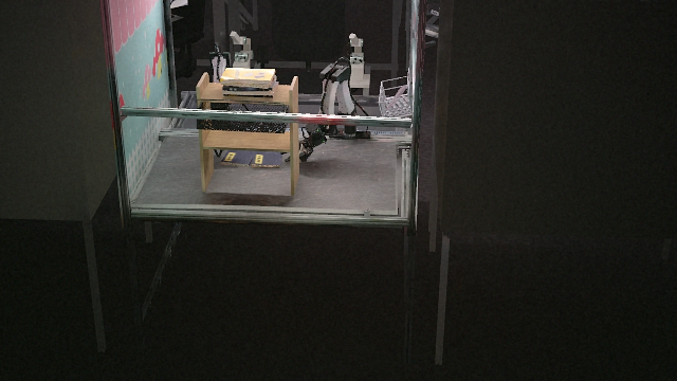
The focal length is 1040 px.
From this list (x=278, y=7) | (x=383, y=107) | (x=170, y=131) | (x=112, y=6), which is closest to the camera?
(x=112, y=6)

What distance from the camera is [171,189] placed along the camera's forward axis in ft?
14.756

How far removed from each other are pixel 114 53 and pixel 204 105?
42.2cm

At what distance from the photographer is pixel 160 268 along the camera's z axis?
200.02 inches

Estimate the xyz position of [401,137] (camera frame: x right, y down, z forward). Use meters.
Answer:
(0.305, -0.259, 5.021)

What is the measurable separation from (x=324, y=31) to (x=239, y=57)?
0.997 m

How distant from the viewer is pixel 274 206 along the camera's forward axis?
14.300 feet

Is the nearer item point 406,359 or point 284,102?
point 284,102

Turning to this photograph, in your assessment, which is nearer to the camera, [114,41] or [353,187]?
[114,41]

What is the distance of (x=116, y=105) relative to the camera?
13.599 feet

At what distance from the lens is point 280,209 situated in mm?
4361

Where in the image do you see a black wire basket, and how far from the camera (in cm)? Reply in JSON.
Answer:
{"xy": [231, 127], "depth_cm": 424.4}

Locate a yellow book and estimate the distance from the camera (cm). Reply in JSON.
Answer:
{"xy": [231, 76], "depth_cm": 429.8}

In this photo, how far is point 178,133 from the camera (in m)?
5.040

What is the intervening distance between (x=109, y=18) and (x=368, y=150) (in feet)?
4.706

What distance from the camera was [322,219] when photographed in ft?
14.216

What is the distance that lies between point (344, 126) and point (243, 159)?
54.2 cm

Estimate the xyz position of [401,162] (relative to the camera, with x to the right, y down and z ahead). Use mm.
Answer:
(300, -134, 4944)

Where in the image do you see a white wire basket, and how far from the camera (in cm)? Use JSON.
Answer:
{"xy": [384, 103], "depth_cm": 454.2}

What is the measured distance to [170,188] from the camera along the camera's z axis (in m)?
4.507
